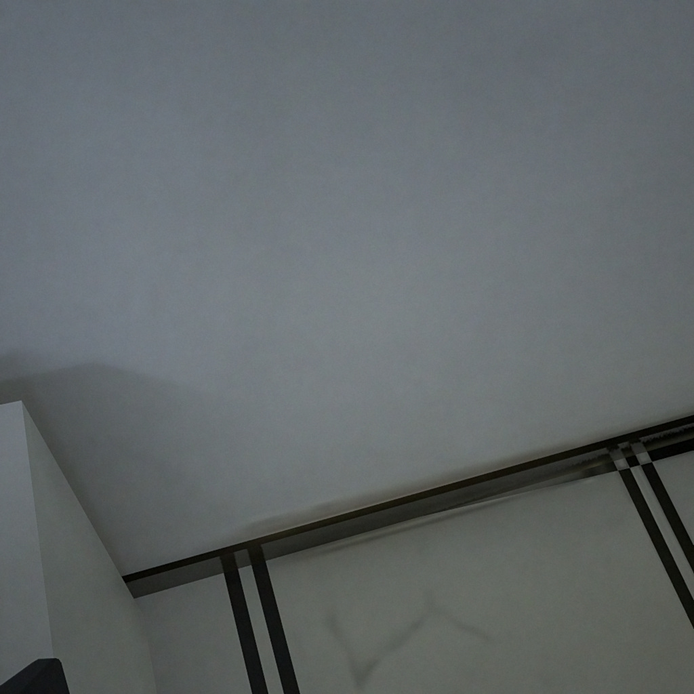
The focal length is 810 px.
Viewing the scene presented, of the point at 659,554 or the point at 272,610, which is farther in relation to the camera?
the point at 659,554

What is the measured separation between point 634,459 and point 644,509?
0.259 ft

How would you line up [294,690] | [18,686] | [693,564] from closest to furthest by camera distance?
[18,686]
[294,690]
[693,564]

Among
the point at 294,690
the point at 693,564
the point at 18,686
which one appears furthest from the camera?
the point at 693,564

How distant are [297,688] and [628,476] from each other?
0.57 meters

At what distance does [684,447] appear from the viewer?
1.25 metres

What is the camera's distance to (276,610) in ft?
3.50

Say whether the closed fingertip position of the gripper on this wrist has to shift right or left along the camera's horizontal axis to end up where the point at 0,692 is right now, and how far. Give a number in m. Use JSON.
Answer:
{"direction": "left", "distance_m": 0.048}

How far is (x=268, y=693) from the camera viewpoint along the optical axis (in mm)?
1017

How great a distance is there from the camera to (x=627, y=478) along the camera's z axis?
121.3cm

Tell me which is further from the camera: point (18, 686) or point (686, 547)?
point (686, 547)

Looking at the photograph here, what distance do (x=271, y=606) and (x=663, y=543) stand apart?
56.5 centimetres

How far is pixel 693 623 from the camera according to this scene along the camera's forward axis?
111.6 cm

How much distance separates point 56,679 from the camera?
0.10 metres

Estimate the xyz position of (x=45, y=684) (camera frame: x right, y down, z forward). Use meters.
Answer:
(-0.037, 0.042, 0.101)

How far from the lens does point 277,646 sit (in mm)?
1046

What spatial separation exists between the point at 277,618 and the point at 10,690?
1018 millimetres

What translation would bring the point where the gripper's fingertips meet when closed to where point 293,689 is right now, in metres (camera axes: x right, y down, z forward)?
(-0.074, 0.388, 0.916)

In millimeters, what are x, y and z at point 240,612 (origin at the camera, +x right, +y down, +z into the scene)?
(-138, 346, 1062)

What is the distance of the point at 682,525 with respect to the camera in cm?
118.5

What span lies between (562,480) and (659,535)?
154mm

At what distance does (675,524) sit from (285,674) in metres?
0.60

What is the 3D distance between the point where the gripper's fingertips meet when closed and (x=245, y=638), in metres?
1.01

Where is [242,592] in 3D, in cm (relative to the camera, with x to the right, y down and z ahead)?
(-13.8, 32.3, 107.4)

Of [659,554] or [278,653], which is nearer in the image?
[278,653]

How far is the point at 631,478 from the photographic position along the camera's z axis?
121.3 cm
